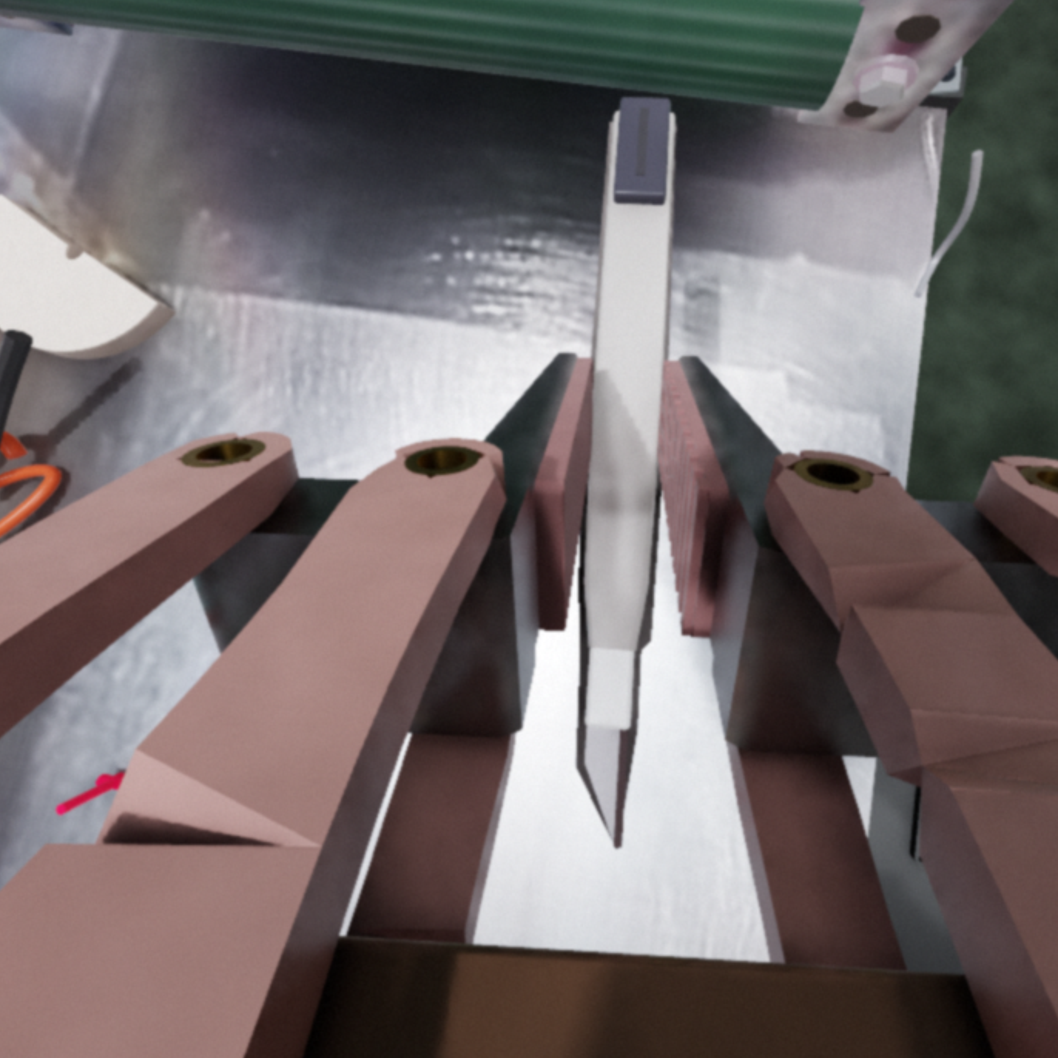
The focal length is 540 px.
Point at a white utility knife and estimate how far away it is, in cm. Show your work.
Position in the image: (620, 290)
Opposite edges: (602, 821), (646, 97)
Apparent span = sqrt((646 - 602)^2 + (821 - 97)^2) = 725 px
Real span: about 15.4 cm
Distance from the camera = focal length * real span / apparent span = 540 * 15.4 / 725 = 11.5 cm
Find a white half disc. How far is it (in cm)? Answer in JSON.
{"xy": [77, 286], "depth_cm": 24.8}
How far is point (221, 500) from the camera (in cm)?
3.8
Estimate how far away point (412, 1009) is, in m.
0.017
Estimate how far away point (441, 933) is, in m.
0.038
